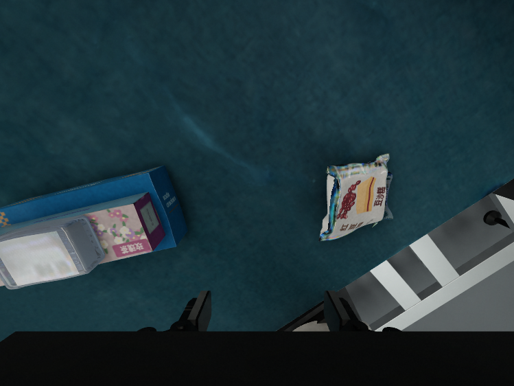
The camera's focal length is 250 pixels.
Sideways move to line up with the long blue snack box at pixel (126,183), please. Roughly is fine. left by 16 centimeters
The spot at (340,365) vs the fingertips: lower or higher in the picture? lower
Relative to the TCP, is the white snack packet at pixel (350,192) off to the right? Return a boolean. true
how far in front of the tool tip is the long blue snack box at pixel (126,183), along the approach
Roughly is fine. ~11 centimeters
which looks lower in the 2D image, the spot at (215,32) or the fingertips the fingertips
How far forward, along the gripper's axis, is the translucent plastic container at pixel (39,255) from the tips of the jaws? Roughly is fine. ~5 centimeters
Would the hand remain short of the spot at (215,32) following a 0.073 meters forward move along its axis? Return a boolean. true
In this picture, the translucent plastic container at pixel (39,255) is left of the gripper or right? left
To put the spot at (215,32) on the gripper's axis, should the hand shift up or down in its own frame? up
